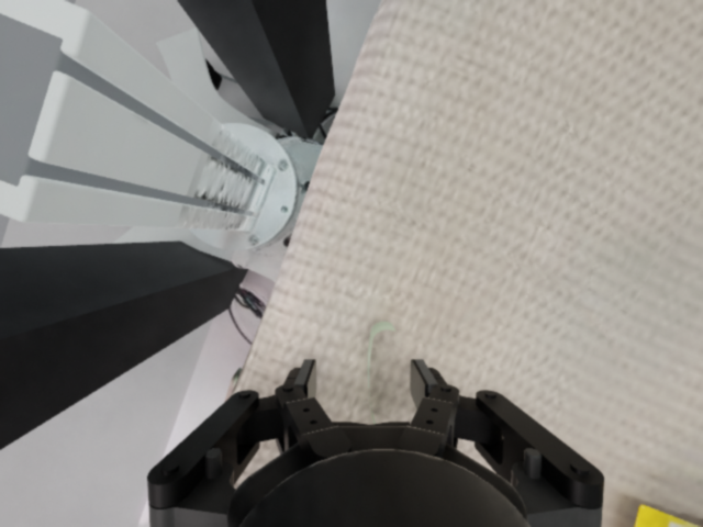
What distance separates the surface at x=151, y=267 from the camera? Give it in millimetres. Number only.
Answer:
537
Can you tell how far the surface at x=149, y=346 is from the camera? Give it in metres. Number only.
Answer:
0.533
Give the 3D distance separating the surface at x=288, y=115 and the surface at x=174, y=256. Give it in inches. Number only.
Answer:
14.8
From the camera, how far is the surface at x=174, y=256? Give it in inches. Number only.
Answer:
25.4
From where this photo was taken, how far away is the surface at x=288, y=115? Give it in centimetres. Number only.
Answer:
72.3
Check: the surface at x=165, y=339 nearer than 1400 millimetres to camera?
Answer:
yes
